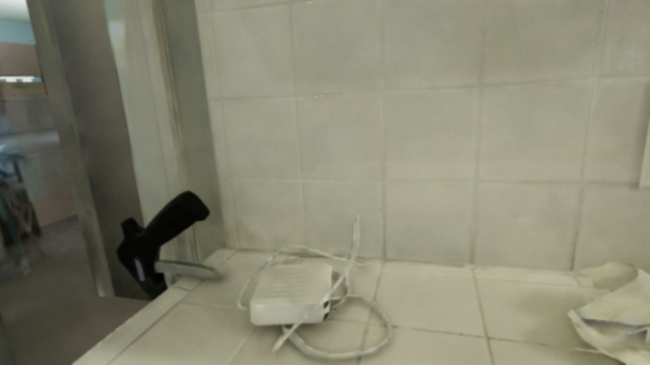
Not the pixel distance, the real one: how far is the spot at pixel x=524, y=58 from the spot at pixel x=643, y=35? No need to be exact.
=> 10 cm
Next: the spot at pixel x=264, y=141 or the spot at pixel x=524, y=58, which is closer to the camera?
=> The spot at pixel x=524, y=58
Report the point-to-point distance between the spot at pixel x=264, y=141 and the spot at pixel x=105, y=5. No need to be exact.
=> 29 cm
